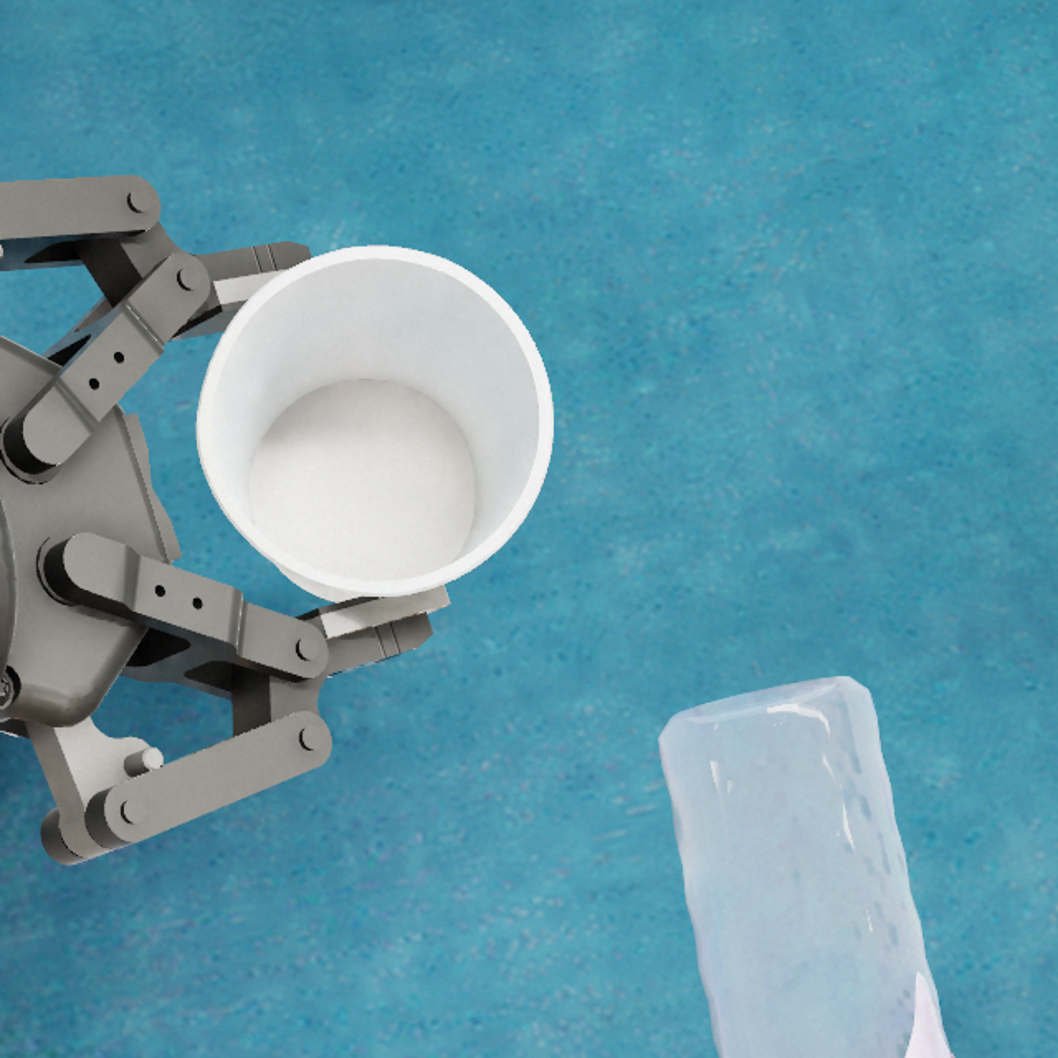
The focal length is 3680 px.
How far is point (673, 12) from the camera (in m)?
0.985
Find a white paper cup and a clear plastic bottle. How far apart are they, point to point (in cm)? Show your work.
White paper cup: at (425, 470), depth ≈ 84.7 cm
Clear plastic bottle: at (762, 781), depth ≈ 89.8 cm
Gap in the image plane ≈ 11.0 cm
Depth gap = 89.8 - 84.7 = 5.1 cm
Total distance = sqrt(gap in the image plane^2 + depth gap^2) = sqrt(11.0^2 + 5.1^2) = 12.1 cm
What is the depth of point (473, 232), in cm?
97.4
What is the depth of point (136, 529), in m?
0.742
